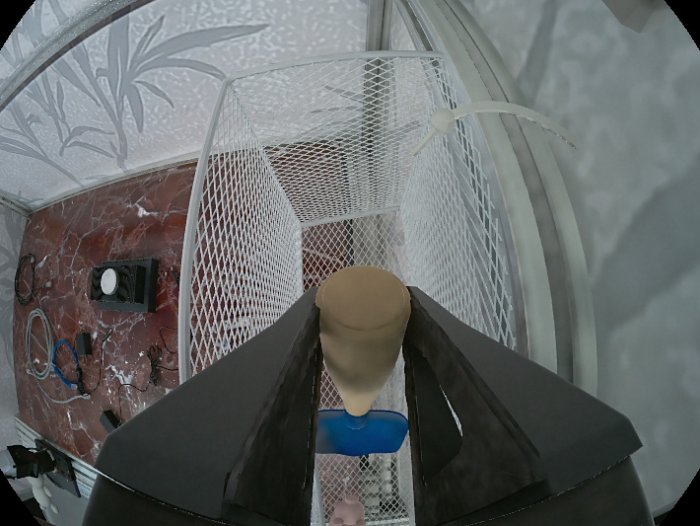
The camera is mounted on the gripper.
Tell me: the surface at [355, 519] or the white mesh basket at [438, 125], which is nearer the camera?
The white mesh basket at [438, 125]
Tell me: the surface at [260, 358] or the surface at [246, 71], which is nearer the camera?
The surface at [260, 358]
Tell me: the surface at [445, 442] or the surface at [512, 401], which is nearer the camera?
The surface at [512, 401]
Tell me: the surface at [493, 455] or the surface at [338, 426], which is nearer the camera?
The surface at [493, 455]
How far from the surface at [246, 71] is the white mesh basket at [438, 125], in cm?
~8.0 cm
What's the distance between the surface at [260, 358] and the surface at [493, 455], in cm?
~4.0 cm
